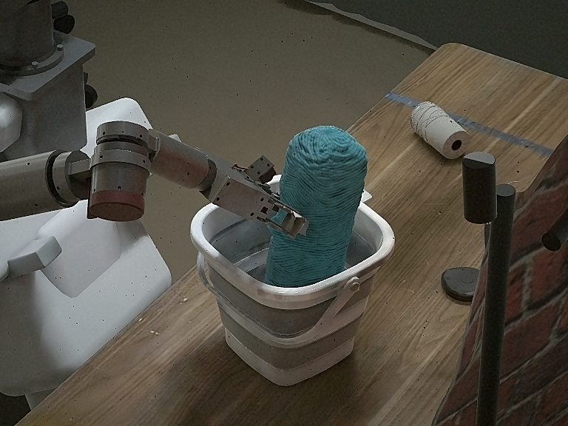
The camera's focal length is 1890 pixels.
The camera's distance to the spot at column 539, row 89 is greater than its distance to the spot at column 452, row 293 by 0.47 meters.
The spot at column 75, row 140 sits 3.01 meters from the camera.
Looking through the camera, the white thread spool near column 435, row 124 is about 3.04 meters away.
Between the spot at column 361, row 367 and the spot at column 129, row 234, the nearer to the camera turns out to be the spot at column 361, row 367.
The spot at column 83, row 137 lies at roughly 3.03 meters from the camera.
